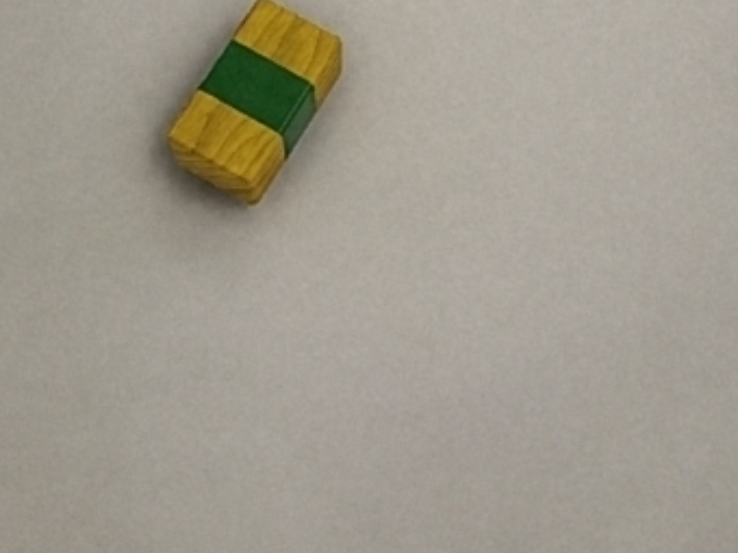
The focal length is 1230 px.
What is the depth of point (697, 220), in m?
0.337
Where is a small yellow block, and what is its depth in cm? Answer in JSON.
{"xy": [276, 48], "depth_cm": 31.4}
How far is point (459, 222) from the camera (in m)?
0.330
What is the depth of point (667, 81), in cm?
34.7
